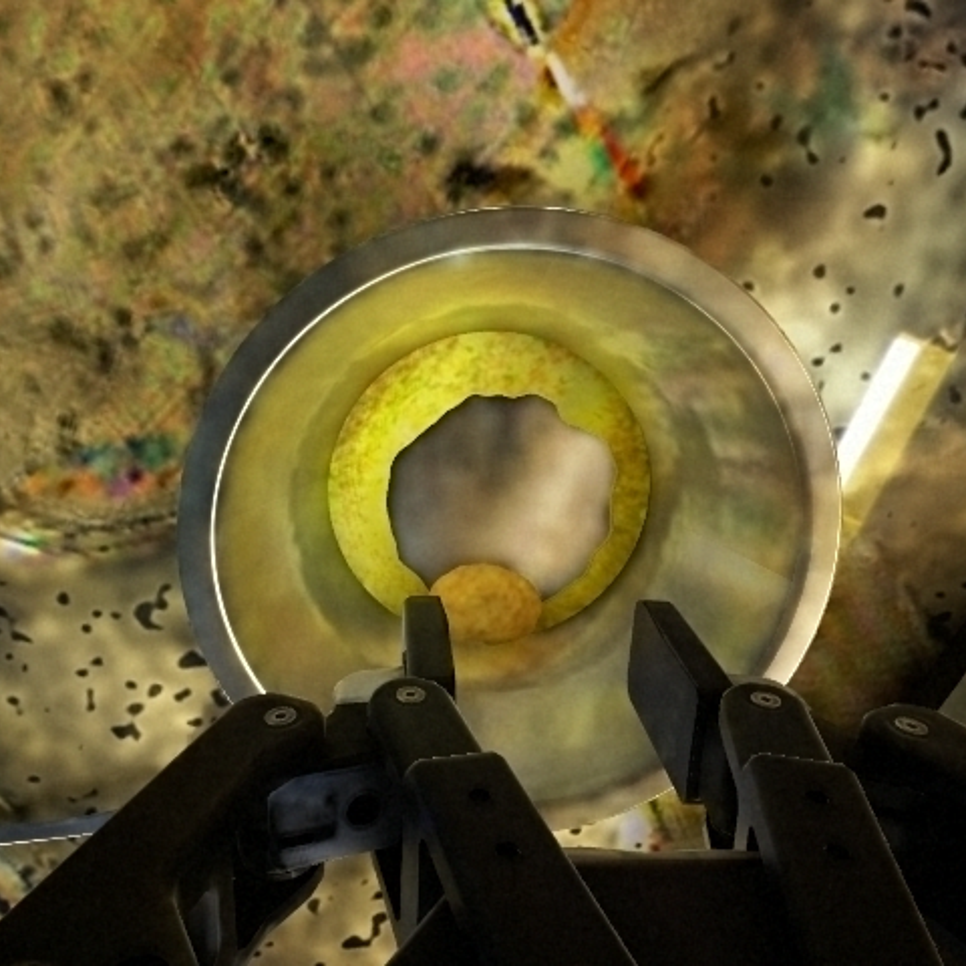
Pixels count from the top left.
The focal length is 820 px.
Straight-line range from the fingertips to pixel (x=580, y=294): 0.073 m.
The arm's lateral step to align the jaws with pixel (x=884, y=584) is 0.109 m to the right.
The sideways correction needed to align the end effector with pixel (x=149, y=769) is 0.101 m to the left.
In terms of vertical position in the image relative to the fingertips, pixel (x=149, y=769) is further down.
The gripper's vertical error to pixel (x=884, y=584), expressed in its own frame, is 0.015 m down.
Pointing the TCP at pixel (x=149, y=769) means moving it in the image down.
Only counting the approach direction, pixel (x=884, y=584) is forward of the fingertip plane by 0.059 m.
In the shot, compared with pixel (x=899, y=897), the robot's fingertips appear higher.
